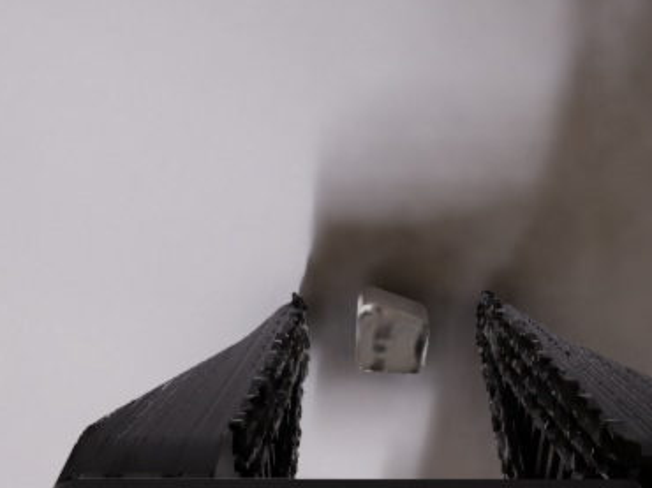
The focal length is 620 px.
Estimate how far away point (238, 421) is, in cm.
7.9
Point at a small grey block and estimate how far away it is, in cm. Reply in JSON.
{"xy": [383, 314], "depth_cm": 14.6}
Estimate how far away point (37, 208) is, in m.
0.15
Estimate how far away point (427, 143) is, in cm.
14.0
